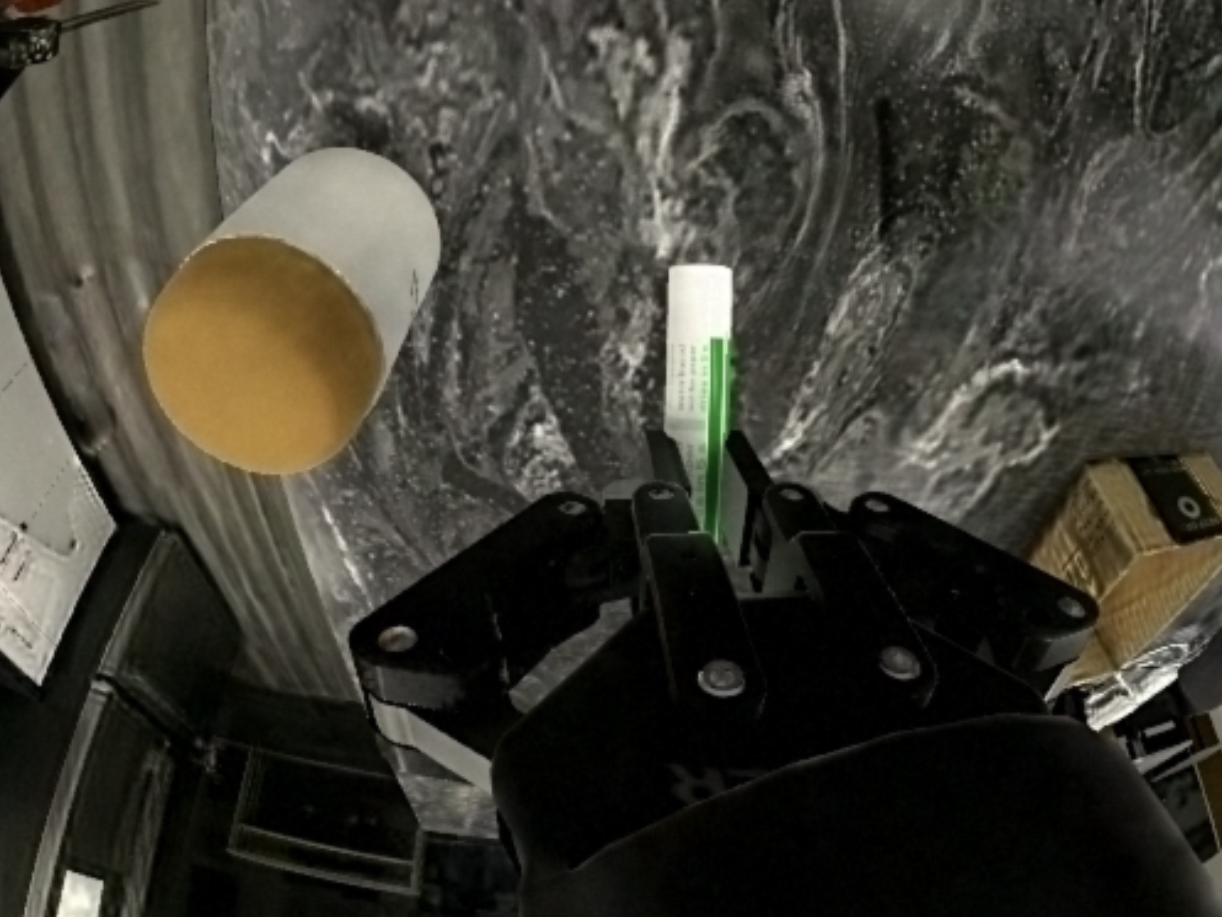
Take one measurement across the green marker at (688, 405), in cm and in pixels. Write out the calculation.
True span ≈ 1.7 cm
Endpoints: (666, 405), (729, 407)
Span in pixels = √((729 − 666)² + (407 − 405)²) = 63 px
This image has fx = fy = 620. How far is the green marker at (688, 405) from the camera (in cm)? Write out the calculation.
Depth = focal length × true span / span in pixels = 620 × 1.7 / 63 = 16.7 cm
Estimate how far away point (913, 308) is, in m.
0.275
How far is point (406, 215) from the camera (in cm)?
22.0
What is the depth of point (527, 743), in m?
0.070
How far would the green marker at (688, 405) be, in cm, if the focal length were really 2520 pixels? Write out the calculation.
Depth = focal length × true span / span in pixels = 2520 × 1.7 / 63 = 68.0 cm
